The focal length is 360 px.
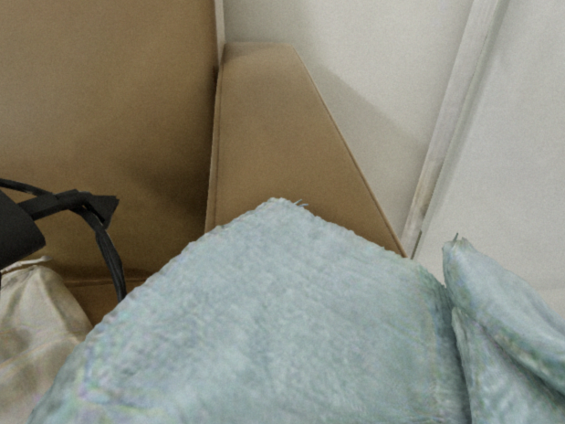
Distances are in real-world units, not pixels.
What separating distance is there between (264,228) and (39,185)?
0.349 metres

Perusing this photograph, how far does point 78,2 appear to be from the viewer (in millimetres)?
373

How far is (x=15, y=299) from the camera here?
38.5 cm

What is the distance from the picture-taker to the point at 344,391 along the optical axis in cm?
10.3

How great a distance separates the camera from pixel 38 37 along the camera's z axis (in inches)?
14.72

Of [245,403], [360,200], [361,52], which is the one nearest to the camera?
[245,403]

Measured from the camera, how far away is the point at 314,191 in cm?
20.9

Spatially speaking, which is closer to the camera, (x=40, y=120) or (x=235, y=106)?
(x=235, y=106)

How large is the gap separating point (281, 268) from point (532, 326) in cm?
8.7

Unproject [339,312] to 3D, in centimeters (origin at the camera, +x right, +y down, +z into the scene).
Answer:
(2.1, 3.7, 12.9)

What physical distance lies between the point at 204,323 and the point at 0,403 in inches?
11.87

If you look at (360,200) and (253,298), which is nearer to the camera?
(253,298)

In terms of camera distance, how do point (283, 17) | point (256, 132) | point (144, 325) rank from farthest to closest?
1. point (283, 17)
2. point (256, 132)
3. point (144, 325)

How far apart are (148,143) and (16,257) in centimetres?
24.5

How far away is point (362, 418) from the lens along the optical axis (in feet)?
0.313

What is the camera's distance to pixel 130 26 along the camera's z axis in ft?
1.253

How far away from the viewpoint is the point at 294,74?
386mm

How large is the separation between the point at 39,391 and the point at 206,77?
34.0 centimetres

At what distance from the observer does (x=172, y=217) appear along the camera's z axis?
0.450 m

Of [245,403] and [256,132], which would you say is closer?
[245,403]

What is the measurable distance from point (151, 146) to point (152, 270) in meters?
0.202

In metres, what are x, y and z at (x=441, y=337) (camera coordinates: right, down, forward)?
(0.055, 0.043, 0.121)

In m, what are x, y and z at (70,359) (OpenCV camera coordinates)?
(-0.063, 0.044, 0.108)
